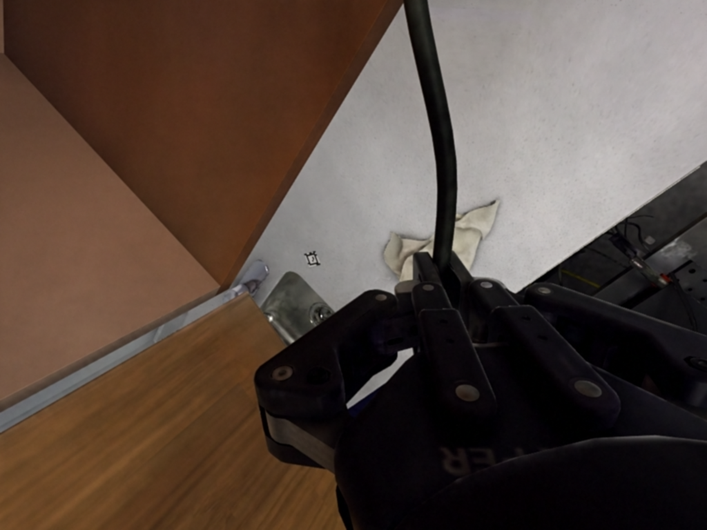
the black cable at <431, 86> vs the faucet at <256, 272>, which is further away
Options: the black cable | the faucet
=> the faucet
Compared with the spot at pixel <232, 277>, is the spot at pixel <308, 355> closer to the camera?
Options: Yes | No
=> Yes
Please determine whether the spot at pixel <320, 406> is closer to the camera than the spot at pixel <112, 324>.
Options: Yes | No
=> Yes
At what distance from the camera does the spot at pixel <90, 29> appear?
Options: 6.0 cm | 12.9 cm | 27.4 cm
=> 27.4 cm
What distance is the spot at pixel <366, 419> from the camera at?
Options: 2.3 cm | 7.8 cm | 4.2 cm
=> 7.8 cm
Depth to the spot at pixel <302, 464>, please.
Options: 5.5 cm | 3.2 cm | 1.9 cm | 9.3 cm
=> 9.3 cm
